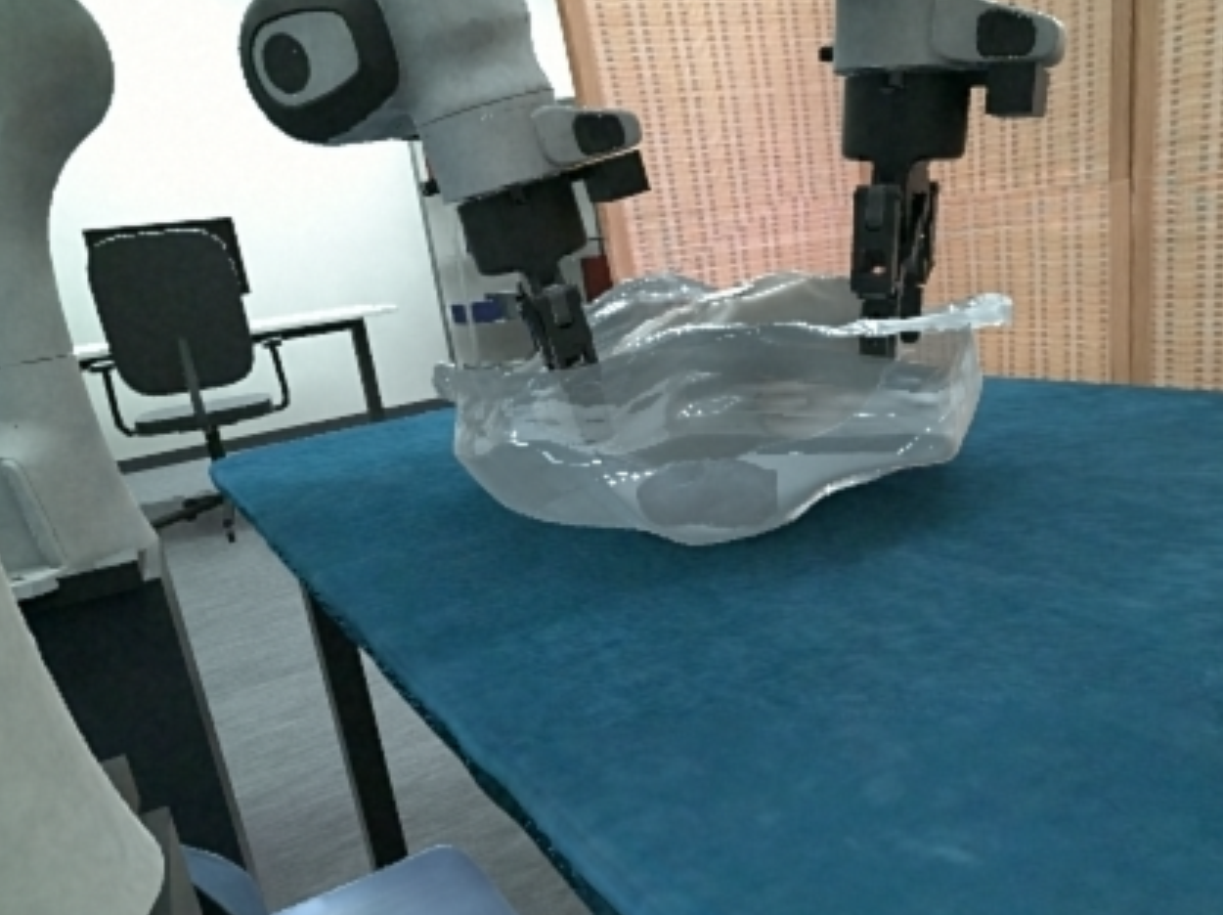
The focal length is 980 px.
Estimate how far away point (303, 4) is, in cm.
55.3
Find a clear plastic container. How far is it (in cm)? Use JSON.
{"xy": [766, 435], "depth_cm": 52.7}
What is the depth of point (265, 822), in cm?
169.8
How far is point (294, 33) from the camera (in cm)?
56.1
